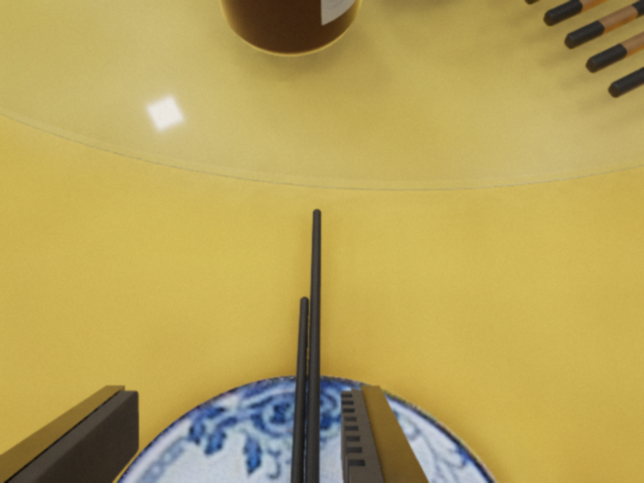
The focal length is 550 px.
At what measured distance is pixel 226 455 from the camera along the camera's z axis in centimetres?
21.7

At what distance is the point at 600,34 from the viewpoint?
0.908ft

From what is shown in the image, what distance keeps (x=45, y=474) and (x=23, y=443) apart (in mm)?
11

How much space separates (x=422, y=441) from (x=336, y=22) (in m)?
0.192

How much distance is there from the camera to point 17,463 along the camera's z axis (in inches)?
2.73

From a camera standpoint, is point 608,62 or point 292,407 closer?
point 292,407

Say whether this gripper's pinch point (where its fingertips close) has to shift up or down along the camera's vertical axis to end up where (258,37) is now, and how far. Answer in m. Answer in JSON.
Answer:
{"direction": "up", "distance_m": 0.132}

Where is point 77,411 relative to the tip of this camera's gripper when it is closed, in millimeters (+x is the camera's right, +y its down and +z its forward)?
(-25, -6, -14)

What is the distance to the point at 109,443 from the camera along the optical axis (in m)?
0.088

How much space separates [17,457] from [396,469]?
49 millimetres

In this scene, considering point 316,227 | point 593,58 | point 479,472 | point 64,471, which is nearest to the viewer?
point 64,471

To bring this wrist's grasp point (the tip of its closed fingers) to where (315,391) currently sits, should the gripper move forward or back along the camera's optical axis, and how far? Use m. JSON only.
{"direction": "forward", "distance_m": 0.108}

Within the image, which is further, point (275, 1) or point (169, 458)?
point (275, 1)

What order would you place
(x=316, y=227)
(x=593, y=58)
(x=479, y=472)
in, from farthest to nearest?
(x=593, y=58), (x=316, y=227), (x=479, y=472)

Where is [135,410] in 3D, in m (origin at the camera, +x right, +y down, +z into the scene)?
(-0.034, 0.031, 0.100)

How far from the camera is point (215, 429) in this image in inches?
8.48

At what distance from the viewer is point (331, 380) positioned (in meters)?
0.217

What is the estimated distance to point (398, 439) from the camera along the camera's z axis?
0.253ft

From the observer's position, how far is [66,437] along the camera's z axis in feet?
0.259

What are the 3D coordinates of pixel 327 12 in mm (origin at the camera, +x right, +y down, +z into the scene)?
(3, -106, 253)

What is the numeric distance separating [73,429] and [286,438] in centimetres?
14.7

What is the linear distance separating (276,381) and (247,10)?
0.166 m

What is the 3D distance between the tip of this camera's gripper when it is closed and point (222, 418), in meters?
0.121

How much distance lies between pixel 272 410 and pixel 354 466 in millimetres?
156

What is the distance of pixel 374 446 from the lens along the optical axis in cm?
7.5

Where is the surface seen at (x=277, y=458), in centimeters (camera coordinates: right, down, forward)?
(-1.8, 8.6, 21.8)

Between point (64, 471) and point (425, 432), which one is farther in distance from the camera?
point (425, 432)
